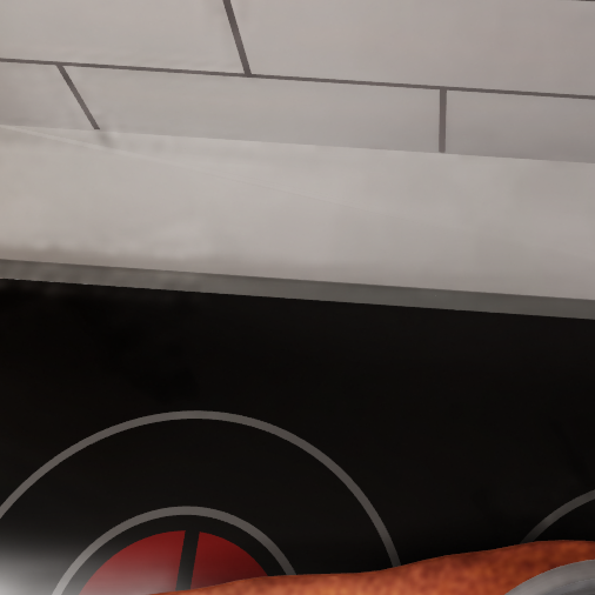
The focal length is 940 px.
How far apart, point to point, are point column 296, row 517 and point column 480, row 581? Use inches. A rough figure will do. -> 2 inches
camera to point column 480, row 581 distance pls
Use inches. A rough figure will do. -> 8 inches
how far between point column 211, row 543 and point column 134, row 144
Use inches. A rough figure will do. -> 5 inches
Say the depth of point column 52, row 169. Use inches. A rough figure will do. -> 11 inches
